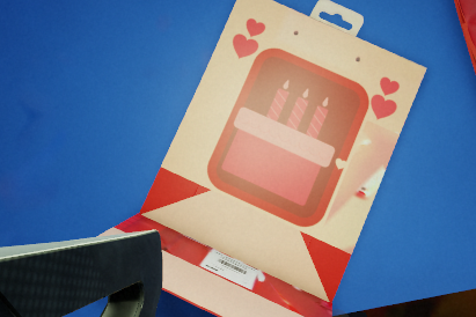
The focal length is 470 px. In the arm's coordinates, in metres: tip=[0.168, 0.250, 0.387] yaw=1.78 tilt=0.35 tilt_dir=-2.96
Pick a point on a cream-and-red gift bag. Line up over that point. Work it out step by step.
Cream-and-red gift bag: pixel (226, 211)
Where the gripper would land: (299, 200)
Gap right in the image ≈ -0.067 m
Gap up in the image ≈ -0.009 m
Image right, in the arm's axes = (cos(yaw), sin(yaw)) = (cos(1.78), sin(1.78)) = (-0.208, 0.978)
Image up, in the arm's axes = (-sin(yaw), cos(yaw)) = (-0.978, -0.208)
Move = gap right × image right + gap up × image up = -0.067 × (-0.208, 0.978) + (-0.009) × (-0.978, -0.208) = (0.023, -0.064) m
New position = tip + move = (0.168, 0.250) + (0.023, -0.064) = (0.191, 0.186) m
Length of the move = √(0.023² + (-0.064)²) = 0.068 m
Lined up before the move (within 0.02 m)? 0.068 ≥ 0.02, so no
